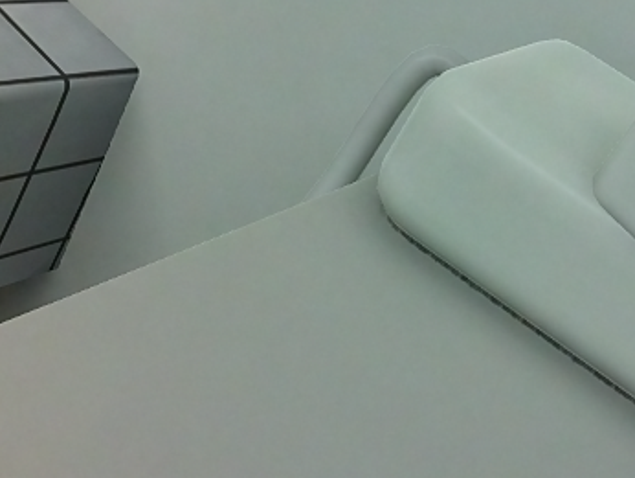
In terms of depth, which comes first from the camera: pixel (498, 451) or pixel (118, 398)? -> pixel (118, 398)
Depth estimate for pixel (279, 118), please. Use mm. Just the number. -> 395
Which one is farther, camera-wise: pixel (230, 89) or pixel (344, 214)? -> pixel (230, 89)
